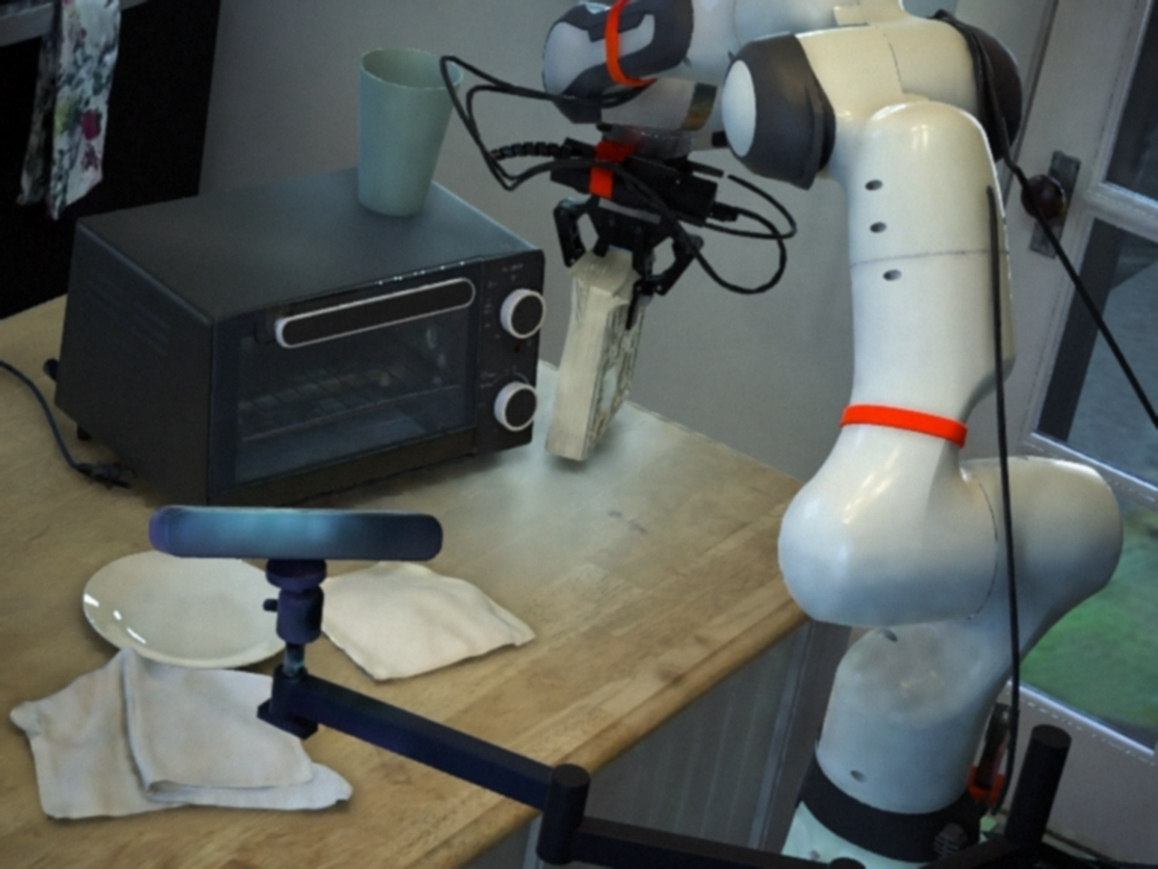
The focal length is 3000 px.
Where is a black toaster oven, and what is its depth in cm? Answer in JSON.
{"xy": [300, 300], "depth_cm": 246.9}
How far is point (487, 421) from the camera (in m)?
2.67
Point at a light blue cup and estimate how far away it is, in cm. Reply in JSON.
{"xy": [398, 83], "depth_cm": 265.9}
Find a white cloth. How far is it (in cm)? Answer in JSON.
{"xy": [92, 765], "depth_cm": 218.9}
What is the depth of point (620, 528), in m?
2.65
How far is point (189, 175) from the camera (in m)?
4.32
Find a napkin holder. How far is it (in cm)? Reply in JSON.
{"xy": [617, 332], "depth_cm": 268.2}
